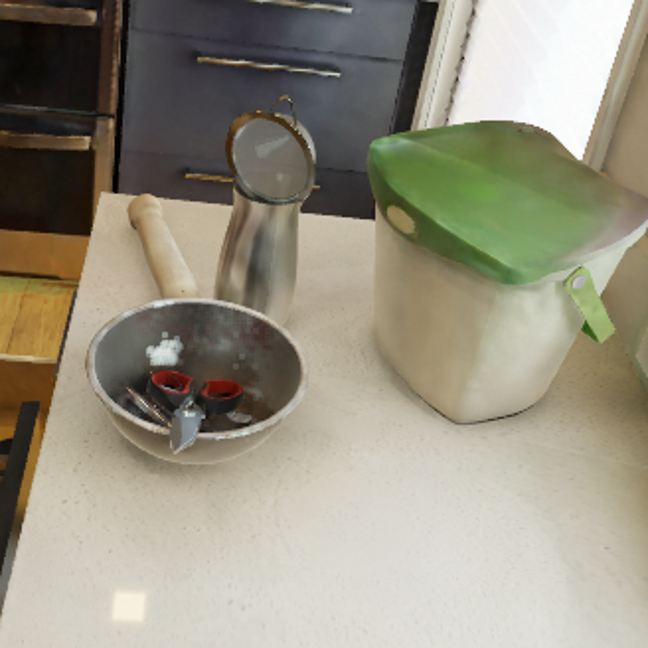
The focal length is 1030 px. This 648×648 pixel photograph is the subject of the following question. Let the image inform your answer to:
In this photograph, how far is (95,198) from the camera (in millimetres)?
2459

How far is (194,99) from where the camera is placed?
240.3 centimetres

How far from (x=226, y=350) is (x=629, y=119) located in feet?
1.995

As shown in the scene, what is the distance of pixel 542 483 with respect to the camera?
0.988m

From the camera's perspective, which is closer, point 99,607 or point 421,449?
point 99,607

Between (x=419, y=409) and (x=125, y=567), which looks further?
(x=419, y=409)

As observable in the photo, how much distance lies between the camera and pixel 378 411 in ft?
3.391

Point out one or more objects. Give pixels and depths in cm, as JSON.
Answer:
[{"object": "red handled utensil", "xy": [180, 402], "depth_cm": 90.6}, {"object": "oven door", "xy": [38, 58], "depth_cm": 223.4}, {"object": "drawer", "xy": [222, 18], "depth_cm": 229.1}, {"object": "strainer", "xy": [253, 147], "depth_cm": 105.8}, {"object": "white bin", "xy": [514, 257], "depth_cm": 89.1}]

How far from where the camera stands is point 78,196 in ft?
8.038

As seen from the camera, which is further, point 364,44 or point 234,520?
point 364,44

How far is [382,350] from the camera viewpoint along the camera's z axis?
111.0cm

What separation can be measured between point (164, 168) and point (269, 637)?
72.77 inches

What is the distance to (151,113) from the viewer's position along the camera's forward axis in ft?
7.915

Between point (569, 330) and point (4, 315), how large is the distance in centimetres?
184.8

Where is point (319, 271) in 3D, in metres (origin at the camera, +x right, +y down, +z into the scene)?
(-0.006, -0.063, 1.224)

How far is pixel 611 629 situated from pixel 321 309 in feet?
1.533

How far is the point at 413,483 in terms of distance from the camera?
96.0 cm

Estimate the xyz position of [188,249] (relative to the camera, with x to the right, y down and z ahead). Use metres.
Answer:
(-0.161, -0.088, 1.217)
